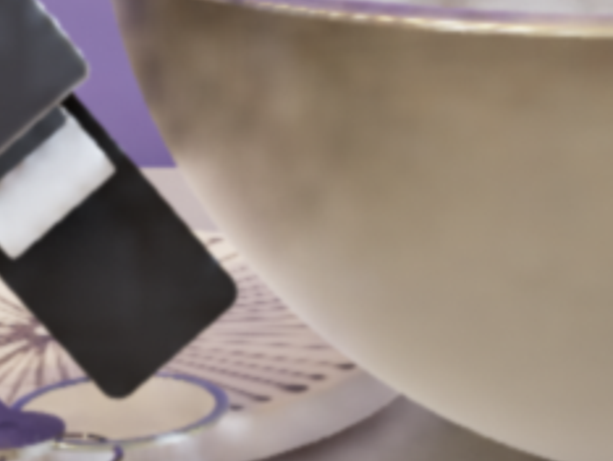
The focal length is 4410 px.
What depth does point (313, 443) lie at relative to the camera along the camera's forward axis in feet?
1.964

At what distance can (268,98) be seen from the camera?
1.750 feet

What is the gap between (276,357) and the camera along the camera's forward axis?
0.610m

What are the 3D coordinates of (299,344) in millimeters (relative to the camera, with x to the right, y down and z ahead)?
(-1, 16, 615)

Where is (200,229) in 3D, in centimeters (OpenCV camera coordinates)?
(-1.7, 0.0, 70.3)

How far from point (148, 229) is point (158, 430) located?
4.7cm

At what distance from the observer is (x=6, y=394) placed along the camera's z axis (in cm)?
60.1

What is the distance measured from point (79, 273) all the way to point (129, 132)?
23.3 centimetres

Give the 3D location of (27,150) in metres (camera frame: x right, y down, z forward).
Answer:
(-0.033, -0.009, 0.518)

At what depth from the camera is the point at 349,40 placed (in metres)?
0.519

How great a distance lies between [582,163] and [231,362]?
110mm

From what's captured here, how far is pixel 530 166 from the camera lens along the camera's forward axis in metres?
0.513

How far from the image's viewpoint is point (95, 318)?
0.540 meters

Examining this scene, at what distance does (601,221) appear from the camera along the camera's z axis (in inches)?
20.20

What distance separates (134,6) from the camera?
1.834 feet
